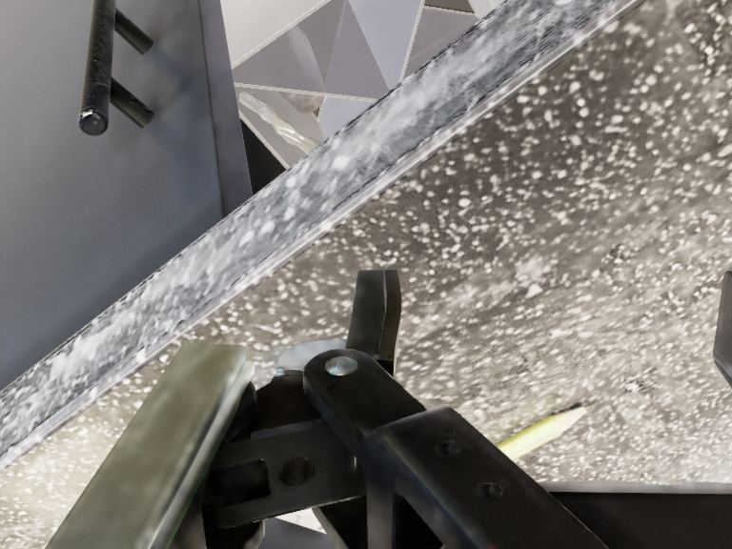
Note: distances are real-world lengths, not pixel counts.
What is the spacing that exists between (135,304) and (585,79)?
5.99 inches

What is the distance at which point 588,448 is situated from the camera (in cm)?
31.8

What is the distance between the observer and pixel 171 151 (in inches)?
13.29

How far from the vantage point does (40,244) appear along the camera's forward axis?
1.215 ft

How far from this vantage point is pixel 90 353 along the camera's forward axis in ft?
0.846

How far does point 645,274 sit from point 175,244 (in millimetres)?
163

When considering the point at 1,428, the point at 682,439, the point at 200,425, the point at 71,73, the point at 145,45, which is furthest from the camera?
the point at 71,73

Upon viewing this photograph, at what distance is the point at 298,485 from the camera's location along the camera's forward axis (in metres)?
0.120

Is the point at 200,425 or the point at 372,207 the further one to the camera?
the point at 372,207

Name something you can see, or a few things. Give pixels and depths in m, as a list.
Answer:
- yellow pencil (524,441): 0.296 m

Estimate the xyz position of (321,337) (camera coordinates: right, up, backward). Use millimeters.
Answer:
(-14, -19, -246)

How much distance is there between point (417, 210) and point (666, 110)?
0.237ft

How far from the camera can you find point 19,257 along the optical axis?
37.7 cm

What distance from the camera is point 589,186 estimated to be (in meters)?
0.227

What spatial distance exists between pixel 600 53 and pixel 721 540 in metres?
0.141

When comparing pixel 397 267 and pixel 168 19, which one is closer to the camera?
pixel 397 267

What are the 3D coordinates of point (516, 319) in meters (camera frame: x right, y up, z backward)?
(0.049, -0.015, -0.259)

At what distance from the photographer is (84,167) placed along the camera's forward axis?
38.9 centimetres
